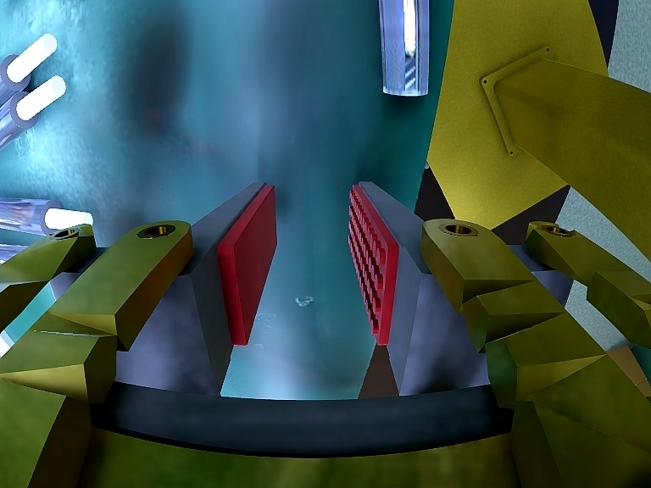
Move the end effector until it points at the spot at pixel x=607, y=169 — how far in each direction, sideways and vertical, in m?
right: 0.340 metres, up: 0.015 metres
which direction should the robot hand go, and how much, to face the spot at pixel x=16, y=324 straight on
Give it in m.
left: 0.244 metres, down: 0.090 metres
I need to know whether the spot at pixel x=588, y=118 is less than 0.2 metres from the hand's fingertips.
no
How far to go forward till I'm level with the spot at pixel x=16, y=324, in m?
0.036 metres
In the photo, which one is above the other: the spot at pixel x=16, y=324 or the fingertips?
the fingertips
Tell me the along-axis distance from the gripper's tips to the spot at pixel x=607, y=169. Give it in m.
0.169 metres
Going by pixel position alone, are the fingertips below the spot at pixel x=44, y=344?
no
